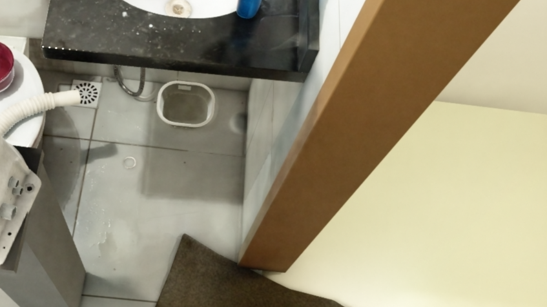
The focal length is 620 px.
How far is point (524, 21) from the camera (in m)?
1.742
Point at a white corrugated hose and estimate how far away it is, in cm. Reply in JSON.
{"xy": [0, 122], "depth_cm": 147.7}
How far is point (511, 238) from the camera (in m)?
1.975
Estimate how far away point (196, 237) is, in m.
1.878
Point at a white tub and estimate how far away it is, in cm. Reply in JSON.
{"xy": [196, 106], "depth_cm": 206.9}
